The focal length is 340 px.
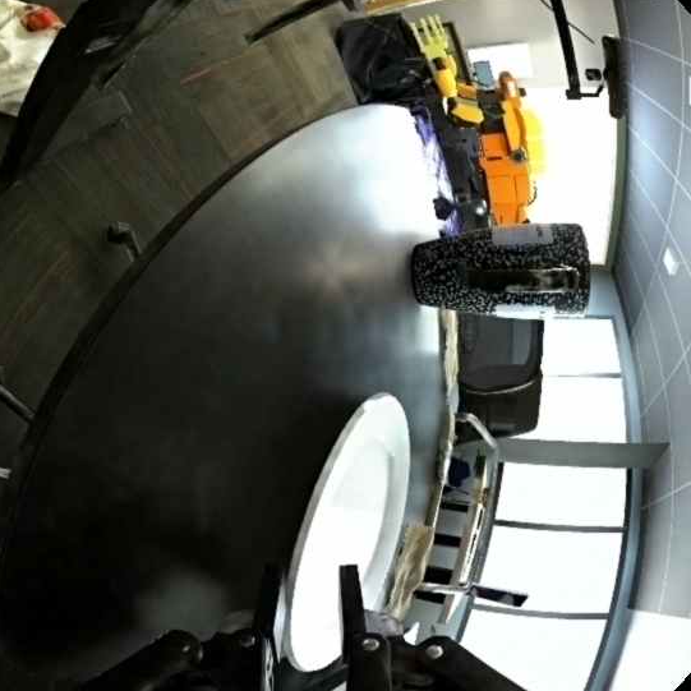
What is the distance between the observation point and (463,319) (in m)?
1.09

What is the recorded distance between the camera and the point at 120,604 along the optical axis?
2.60 inches

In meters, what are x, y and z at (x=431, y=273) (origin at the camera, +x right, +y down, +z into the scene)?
(0.075, -0.062, 0.286)

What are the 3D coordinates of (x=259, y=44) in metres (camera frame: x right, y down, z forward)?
(-0.333, -1.269, 0.999)

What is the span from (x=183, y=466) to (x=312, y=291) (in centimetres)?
9.8

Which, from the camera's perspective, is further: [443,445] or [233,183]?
[443,445]

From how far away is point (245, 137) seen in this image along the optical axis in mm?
1011

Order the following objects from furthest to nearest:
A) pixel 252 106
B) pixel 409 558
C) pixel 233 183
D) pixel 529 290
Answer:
pixel 252 106, pixel 409 558, pixel 529 290, pixel 233 183

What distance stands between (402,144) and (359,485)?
30.5 centimetres

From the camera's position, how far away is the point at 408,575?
351mm

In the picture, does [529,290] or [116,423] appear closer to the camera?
[116,423]

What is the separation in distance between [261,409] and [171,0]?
22.3 cm

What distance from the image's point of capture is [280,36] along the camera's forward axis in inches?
43.44

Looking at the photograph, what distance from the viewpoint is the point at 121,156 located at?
626 millimetres

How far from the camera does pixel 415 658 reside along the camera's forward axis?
0.216ft

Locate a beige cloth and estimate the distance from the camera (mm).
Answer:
(418, 544), 350 mm

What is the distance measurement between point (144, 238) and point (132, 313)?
32.61 inches

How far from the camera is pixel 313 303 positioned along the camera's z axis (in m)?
0.16
